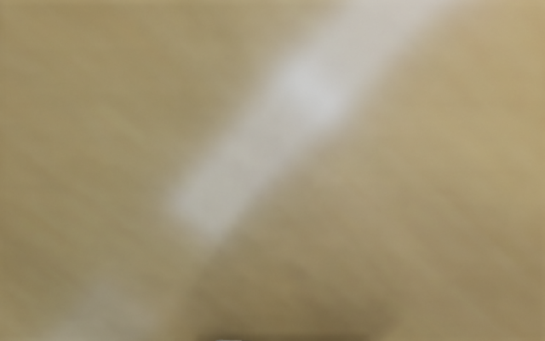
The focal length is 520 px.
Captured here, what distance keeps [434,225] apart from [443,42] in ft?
0.094

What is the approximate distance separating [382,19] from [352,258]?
0.038 m

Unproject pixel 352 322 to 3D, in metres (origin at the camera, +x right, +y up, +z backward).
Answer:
(0.014, -0.026, -0.090)

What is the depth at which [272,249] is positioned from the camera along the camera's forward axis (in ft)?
0.286

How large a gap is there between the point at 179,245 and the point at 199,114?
0.023 m

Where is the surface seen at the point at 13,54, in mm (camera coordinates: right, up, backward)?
(-40, 18, -80)

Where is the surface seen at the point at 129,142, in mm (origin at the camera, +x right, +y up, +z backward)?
(-23, 4, -83)

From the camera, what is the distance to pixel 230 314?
92 millimetres

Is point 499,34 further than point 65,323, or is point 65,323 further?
point 65,323

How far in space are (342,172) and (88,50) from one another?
4.3cm

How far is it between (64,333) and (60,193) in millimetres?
27

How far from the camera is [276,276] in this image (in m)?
0.089

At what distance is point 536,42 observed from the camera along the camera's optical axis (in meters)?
0.074

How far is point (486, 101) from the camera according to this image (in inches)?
3.04

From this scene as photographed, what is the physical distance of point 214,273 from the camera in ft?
0.293

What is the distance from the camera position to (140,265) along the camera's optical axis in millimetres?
90

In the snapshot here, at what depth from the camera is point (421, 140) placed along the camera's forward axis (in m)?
0.080

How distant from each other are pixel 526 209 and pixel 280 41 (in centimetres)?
4.6

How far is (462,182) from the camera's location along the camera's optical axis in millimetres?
81
